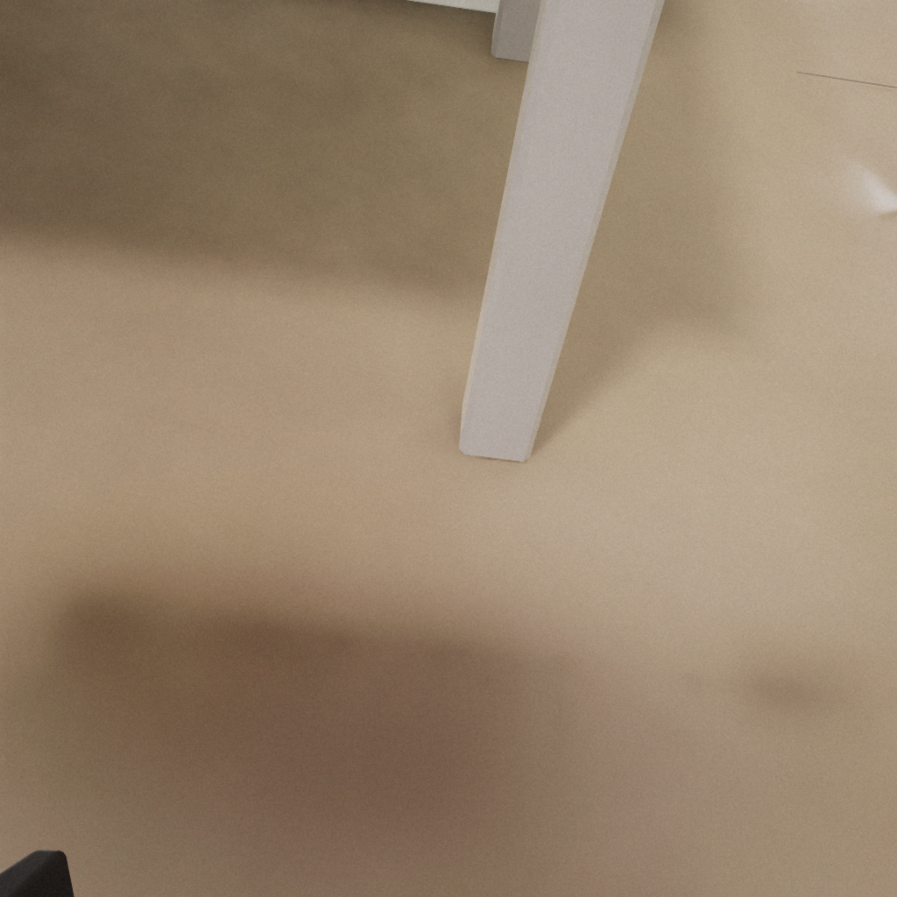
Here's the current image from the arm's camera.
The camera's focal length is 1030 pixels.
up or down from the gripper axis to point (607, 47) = Up.
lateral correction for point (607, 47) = Right.
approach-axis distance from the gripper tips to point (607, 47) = 42.1 centimeters.
